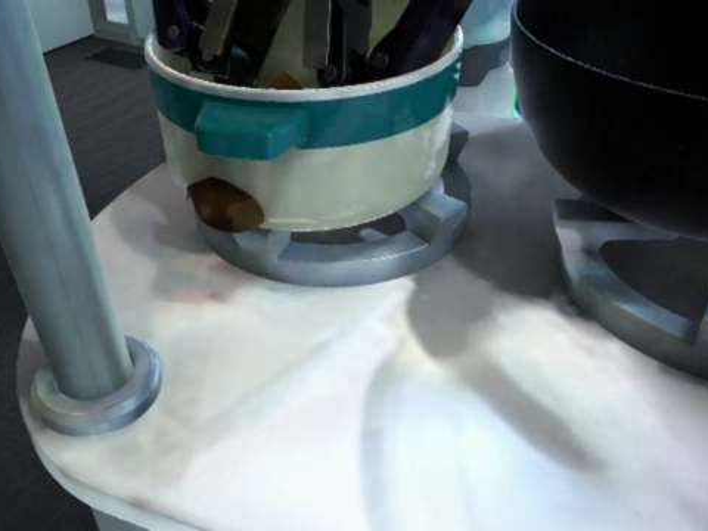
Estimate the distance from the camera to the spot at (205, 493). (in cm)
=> 20.2
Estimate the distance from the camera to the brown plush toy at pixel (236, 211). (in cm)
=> 24.7
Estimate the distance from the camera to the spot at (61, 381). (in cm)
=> 21.6
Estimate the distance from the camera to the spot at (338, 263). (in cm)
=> 27.6
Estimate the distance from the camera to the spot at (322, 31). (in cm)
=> 23.6
